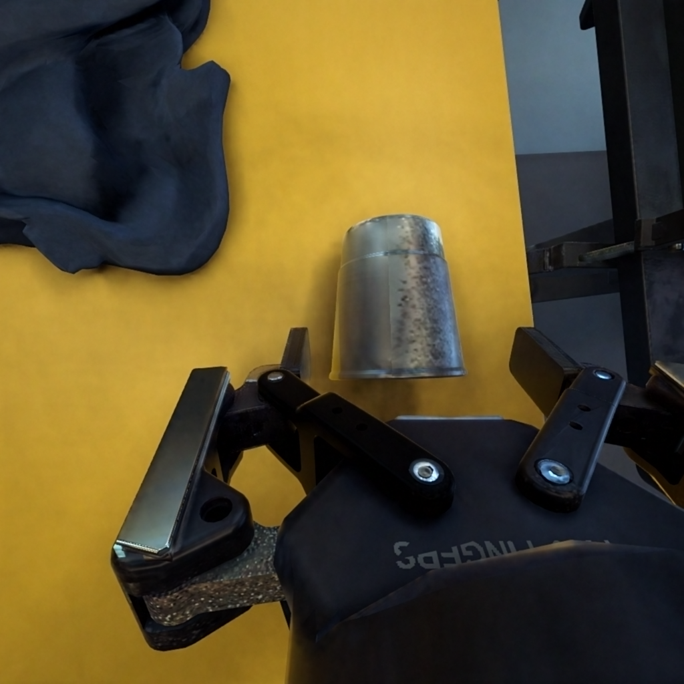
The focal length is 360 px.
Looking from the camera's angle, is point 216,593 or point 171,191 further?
point 171,191

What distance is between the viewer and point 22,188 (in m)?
0.16

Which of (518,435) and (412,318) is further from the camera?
(412,318)

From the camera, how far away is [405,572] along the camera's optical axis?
0.06m

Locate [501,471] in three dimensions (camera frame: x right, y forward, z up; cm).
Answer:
(3.5, 7.9, -2.8)

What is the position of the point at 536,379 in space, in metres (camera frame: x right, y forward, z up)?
(0.073, 0.136, -0.014)

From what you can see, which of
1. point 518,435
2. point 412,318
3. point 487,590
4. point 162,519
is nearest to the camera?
point 487,590

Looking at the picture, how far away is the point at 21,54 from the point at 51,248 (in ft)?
0.28

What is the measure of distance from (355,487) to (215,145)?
0.563 ft

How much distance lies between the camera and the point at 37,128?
155mm

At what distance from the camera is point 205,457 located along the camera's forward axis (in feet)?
0.27

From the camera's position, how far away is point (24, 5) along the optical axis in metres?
0.15

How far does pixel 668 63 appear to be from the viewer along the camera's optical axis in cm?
24.8

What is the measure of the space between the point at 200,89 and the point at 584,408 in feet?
0.66

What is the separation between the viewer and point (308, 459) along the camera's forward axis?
3.89 inches

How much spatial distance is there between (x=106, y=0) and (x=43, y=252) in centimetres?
11.5

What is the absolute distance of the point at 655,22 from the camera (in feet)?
0.80
